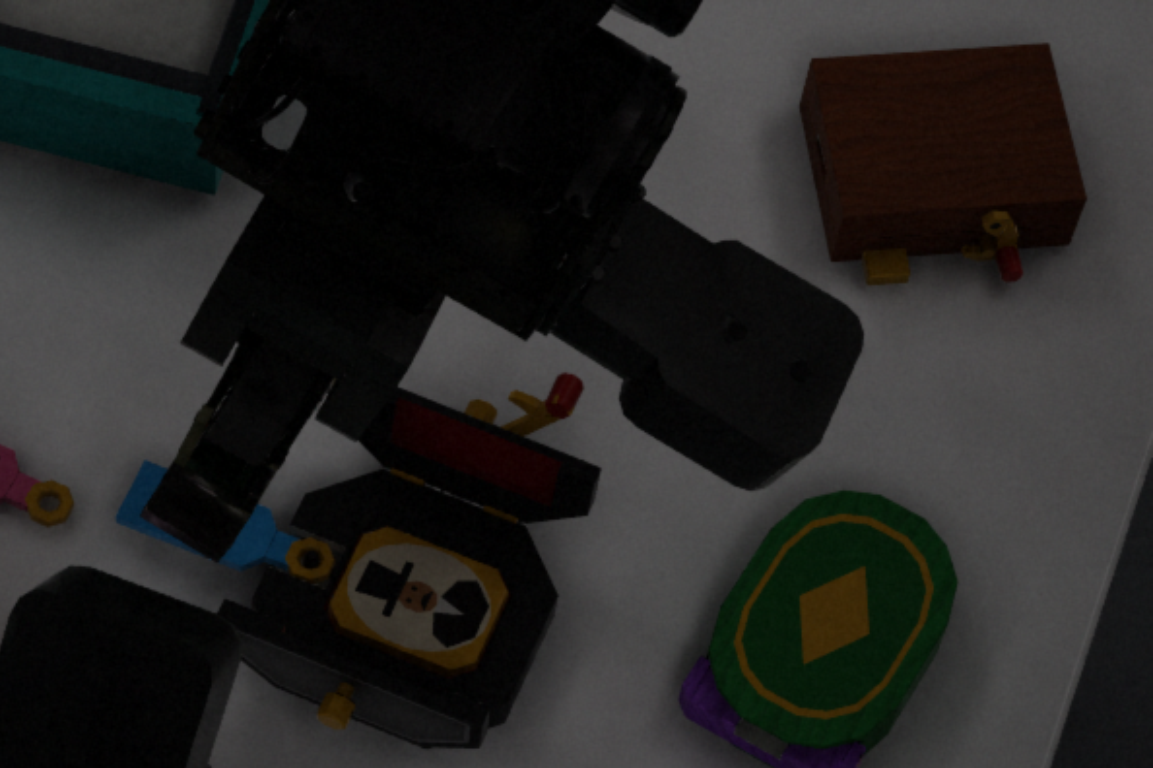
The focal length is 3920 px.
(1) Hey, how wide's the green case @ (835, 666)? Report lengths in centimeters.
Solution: around 6.2cm
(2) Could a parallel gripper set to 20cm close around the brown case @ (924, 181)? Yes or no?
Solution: yes
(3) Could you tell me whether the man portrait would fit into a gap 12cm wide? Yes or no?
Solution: yes
